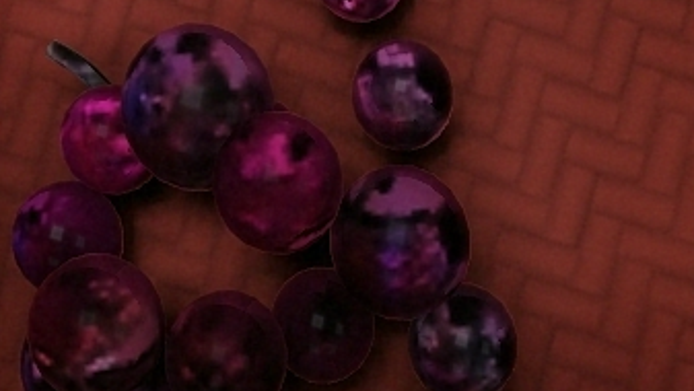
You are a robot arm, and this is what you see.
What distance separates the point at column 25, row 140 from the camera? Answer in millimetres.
Approx. 205 millimetres
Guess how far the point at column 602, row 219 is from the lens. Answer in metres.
Approx. 0.199 metres
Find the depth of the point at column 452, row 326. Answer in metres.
Approx. 0.180 metres
